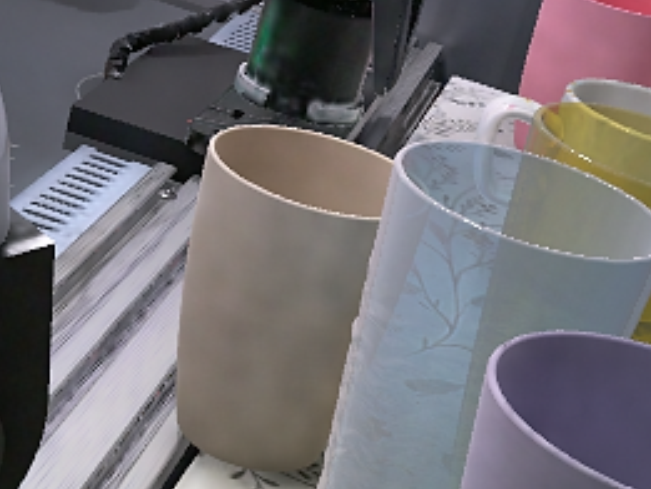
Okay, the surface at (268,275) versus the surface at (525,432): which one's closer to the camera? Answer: The surface at (525,432)
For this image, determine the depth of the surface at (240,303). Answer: 56.2 centimetres
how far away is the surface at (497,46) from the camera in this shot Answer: 120.9 centimetres
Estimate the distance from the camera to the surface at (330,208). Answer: 62.2 centimetres
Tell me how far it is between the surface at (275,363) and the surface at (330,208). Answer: 7.8 centimetres
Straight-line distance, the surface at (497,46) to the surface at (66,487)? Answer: 71.9 centimetres
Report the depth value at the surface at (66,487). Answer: 55.5 centimetres
